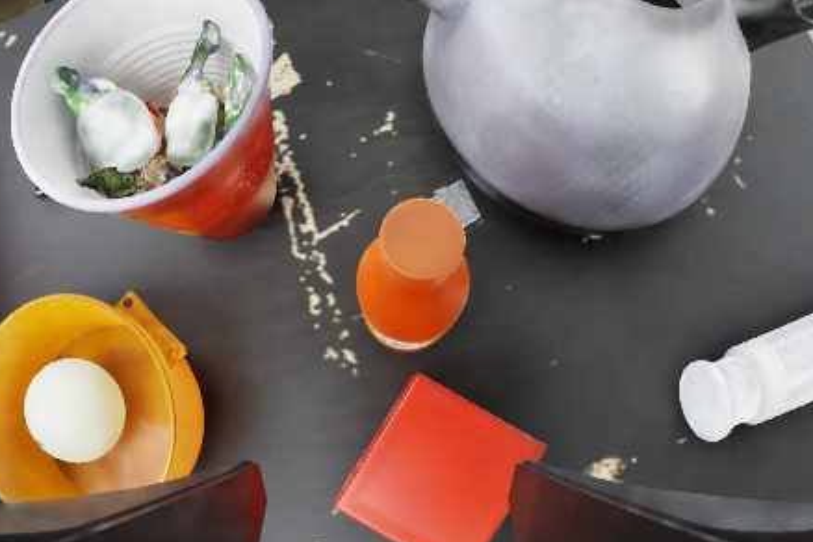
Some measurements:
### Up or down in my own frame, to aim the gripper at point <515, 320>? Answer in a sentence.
In gripper coordinates, pointing straight at point <515, 320> requires the gripper to move down.

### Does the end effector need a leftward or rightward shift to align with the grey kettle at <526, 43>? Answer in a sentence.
Measured against the claw, the grey kettle at <526, 43> lies right.

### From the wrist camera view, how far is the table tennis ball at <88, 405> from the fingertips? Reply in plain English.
Straight-line range from the fingertips to the table tennis ball at <88, 405>: 5.1 in.

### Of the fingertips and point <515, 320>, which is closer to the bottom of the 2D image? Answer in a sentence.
The fingertips are closer to the bottom edge than point <515, 320>.

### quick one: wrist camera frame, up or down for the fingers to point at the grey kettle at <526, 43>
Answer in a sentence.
To point right at the grey kettle at <526, 43>, the image-frame shift for the gripper is up.

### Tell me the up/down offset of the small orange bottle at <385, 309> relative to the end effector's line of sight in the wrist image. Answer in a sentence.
Measured in the wrist cam image, the small orange bottle at <385, 309>'s vertical distance from the end effector's aim line is 0.1 in up.

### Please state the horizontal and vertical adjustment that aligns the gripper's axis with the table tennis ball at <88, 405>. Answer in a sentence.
In the gripper's frame, pointing the fingers straight at the table tennis ball at <88, 405> calls for a shift of 4.1 in to the left and 1.8 in down.

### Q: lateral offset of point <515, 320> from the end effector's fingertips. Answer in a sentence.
I need to move sideways to line up with point <515, 320>, and the move is 2.0 in to the right.

